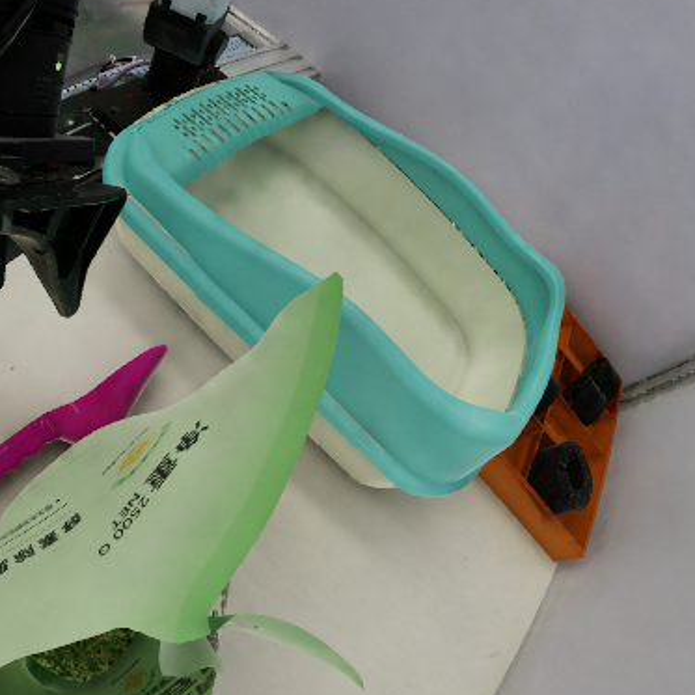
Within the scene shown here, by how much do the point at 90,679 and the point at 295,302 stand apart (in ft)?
0.927

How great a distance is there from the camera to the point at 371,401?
1.353 feet

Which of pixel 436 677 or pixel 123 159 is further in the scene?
pixel 436 677

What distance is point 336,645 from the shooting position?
439 millimetres

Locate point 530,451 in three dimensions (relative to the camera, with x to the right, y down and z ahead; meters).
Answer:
(0.236, 0.124, 0.635)

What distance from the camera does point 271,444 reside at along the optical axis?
148 mm

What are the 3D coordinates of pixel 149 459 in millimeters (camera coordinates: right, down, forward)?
(-81, 46, 202)

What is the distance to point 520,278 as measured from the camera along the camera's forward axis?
0.616 m

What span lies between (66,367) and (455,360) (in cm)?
46.2

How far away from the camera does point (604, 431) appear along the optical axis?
762mm

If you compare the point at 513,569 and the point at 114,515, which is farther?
the point at 513,569

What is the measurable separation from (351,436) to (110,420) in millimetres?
193

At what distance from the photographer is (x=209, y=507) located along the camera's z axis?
0.151 meters

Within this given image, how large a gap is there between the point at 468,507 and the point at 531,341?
20.4cm

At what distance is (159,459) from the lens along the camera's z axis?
0.196 metres

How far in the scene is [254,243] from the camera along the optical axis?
0.389 meters

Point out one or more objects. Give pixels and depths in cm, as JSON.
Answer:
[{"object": "magenta scoop", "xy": [129, 379], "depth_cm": 38.0}]

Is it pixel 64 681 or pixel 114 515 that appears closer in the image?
pixel 114 515
